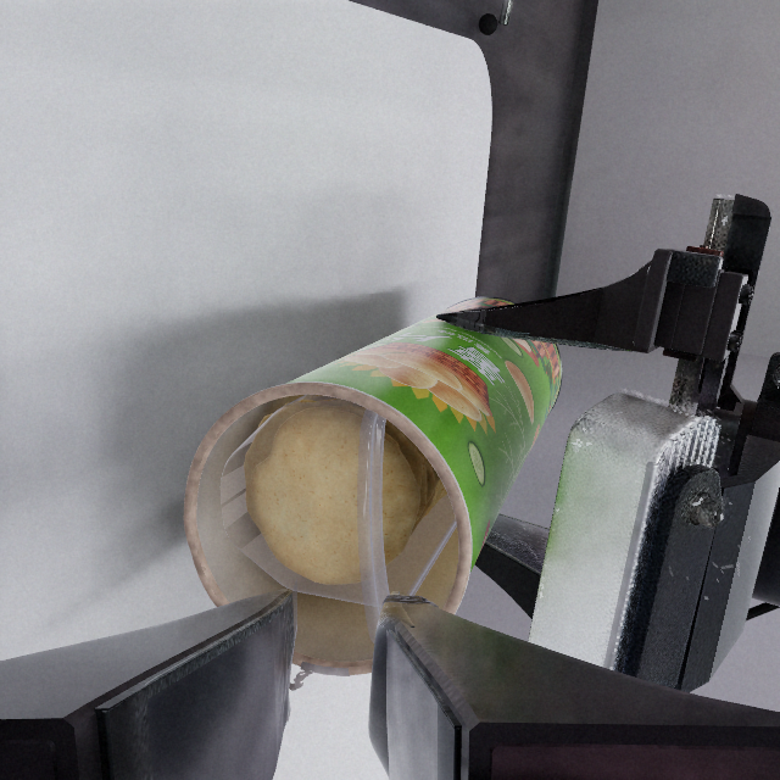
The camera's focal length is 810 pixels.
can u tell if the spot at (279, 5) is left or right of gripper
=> Left
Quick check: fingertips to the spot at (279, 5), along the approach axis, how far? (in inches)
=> 5.0 inches
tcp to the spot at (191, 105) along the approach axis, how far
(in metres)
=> 0.092 metres
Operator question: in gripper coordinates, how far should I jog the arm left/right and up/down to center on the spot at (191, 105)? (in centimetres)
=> Left 4.2 centimetres, up 9.4 centimetres
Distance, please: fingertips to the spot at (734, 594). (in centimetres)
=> 10.2 centimetres
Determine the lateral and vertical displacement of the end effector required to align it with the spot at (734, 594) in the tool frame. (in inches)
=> Right 3.5 inches, down 0.8 inches
